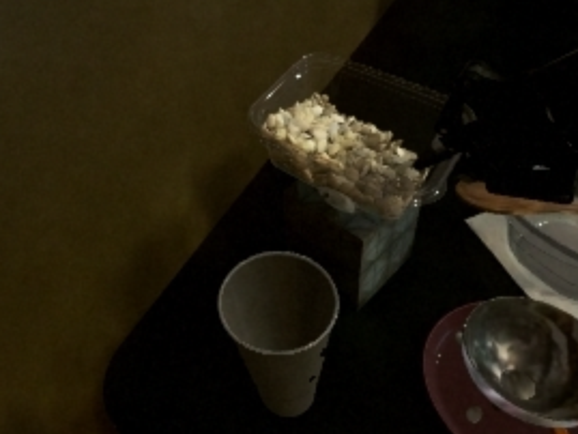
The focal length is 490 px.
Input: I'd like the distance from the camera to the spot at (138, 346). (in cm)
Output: 57.7 centimeters
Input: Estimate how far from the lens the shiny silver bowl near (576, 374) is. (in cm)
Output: 53.8 centimeters
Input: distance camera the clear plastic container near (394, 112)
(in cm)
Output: 52.0 centimeters
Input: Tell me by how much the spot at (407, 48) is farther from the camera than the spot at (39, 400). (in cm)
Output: 54.3 centimeters
